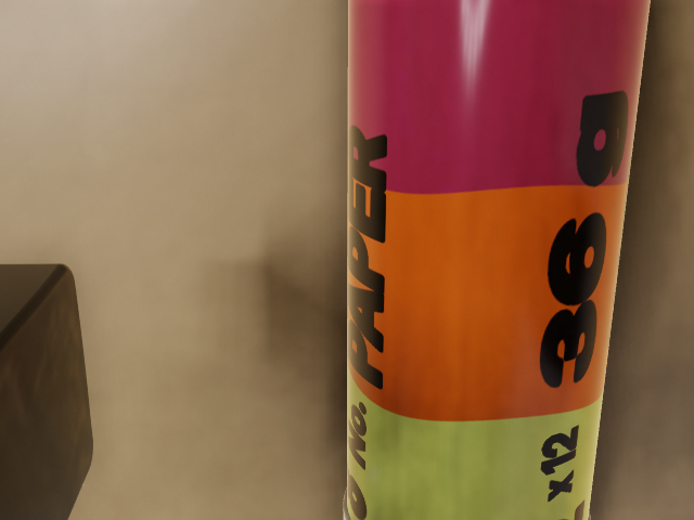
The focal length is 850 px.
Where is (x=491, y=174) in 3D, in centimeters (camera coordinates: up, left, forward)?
(0.8, -1.3, 7.6)

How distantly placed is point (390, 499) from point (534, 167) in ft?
0.130

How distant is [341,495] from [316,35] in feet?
0.211

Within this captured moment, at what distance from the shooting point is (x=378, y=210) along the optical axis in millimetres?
82

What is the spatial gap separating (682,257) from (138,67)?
72mm

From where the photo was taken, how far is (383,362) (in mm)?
87

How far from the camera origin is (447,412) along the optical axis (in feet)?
0.277

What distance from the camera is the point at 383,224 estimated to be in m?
0.082

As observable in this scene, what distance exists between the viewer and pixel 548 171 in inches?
2.98

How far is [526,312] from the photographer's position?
80 millimetres

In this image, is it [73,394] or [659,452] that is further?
[659,452]

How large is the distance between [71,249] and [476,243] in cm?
5.7

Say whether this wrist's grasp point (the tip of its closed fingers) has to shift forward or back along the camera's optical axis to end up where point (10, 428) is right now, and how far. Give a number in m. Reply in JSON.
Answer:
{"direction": "back", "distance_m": 0.025}

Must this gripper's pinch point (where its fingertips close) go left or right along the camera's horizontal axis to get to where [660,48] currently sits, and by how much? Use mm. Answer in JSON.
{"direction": "right", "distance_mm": 31}

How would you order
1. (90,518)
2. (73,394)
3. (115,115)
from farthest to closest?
(90,518) → (115,115) → (73,394)

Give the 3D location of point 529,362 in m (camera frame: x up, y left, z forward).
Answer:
(-0.010, -0.018, 0.082)

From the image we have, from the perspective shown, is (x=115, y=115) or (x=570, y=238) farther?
(x=115, y=115)

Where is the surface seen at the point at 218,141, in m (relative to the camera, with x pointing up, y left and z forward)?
(0.015, 0.016, 0.105)

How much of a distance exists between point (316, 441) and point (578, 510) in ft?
0.129

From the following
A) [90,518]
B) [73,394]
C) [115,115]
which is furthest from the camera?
[90,518]

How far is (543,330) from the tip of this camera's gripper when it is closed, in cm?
1.4

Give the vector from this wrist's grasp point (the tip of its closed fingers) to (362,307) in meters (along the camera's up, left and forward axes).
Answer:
(0.003, 0.004, 0.002)

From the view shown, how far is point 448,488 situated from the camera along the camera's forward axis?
0.087 m

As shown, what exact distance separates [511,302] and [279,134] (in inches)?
1.54

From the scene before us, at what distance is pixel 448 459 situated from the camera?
86 mm

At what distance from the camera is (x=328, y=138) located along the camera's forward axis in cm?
10.4

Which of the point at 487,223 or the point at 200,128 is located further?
the point at 200,128
